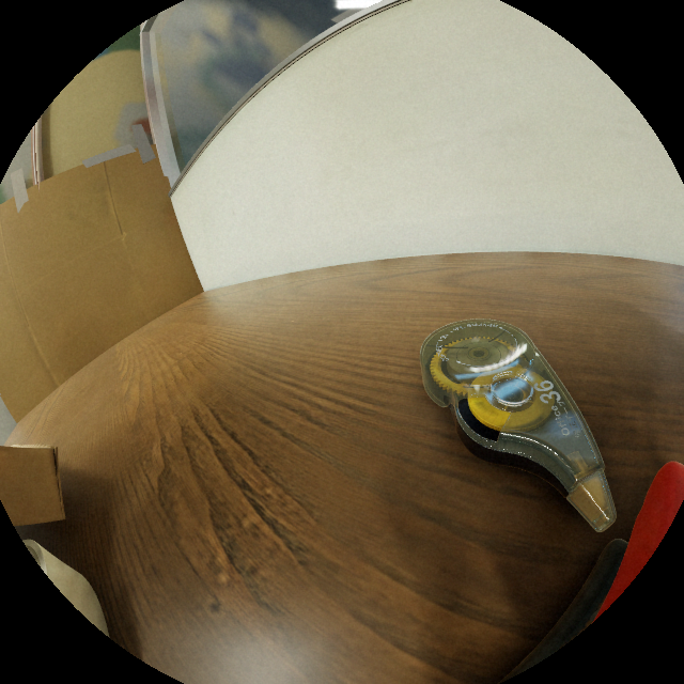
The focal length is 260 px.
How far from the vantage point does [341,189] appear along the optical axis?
333mm

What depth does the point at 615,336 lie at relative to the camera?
80 millimetres

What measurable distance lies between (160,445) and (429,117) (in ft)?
1.281

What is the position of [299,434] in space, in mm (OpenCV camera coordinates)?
(-17, 37, 99)

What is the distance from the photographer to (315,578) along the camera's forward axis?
0.154 ft

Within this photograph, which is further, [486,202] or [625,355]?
[486,202]

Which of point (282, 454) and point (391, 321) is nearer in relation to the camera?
point (282, 454)

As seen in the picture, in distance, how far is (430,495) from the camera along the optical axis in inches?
2.42

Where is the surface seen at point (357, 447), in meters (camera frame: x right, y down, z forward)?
(0.005, 0.037, 0.086)

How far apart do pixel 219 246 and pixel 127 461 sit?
0.620 m

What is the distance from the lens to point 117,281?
0.553 metres

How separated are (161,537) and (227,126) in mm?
627

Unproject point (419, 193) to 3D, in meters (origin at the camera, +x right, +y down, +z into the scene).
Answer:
(0.096, -0.184, 0.276)

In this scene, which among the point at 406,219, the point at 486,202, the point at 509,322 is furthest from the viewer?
the point at 406,219

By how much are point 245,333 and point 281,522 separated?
0.635 feet

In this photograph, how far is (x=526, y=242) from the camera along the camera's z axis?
0.751ft

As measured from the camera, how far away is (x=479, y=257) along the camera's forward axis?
0.829 feet

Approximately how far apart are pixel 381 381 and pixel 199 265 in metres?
0.818

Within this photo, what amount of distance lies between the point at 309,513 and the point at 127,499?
9.6 cm

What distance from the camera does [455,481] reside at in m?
0.062

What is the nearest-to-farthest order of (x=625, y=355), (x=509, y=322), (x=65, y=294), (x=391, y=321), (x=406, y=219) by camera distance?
(x=625, y=355) < (x=509, y=322) < (x=391, y=321) < (x=406, y=219) < (x=65, y=294)

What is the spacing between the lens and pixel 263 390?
13.6 cm

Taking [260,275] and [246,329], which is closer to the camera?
[246,329]
